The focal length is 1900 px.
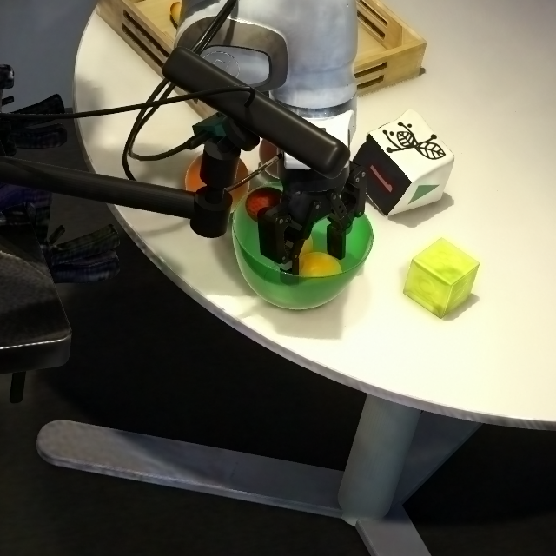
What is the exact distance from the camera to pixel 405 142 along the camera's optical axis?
2.137 meters

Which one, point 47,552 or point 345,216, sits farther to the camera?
point 47,552

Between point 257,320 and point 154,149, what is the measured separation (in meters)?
0.288

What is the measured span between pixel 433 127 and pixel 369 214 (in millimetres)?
195

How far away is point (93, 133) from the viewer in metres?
2.198

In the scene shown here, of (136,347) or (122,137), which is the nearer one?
(122,137)

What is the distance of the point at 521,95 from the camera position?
2.386 metres

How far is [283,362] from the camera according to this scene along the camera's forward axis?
3030 mm

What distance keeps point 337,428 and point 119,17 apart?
0.876 m

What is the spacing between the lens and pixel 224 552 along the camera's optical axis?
107.68 inches

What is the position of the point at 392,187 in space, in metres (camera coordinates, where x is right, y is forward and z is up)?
(0.128, 2.137, 0.102)

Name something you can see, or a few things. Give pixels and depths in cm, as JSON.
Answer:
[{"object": "light green cube", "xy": [450, 277], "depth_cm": 203.5}]

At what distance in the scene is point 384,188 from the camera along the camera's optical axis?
2148 mm

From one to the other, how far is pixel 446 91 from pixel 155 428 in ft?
2.621

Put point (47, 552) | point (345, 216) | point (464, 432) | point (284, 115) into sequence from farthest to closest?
1. point (464, 432)
2. point (47, 552)
3. point (345, 216)
4. point (284, 115)

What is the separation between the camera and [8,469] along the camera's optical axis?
278.5 centimetres

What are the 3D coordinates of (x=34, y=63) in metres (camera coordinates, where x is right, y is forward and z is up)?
(-0.422, 3.292, 0.370)

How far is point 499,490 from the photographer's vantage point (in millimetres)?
2903
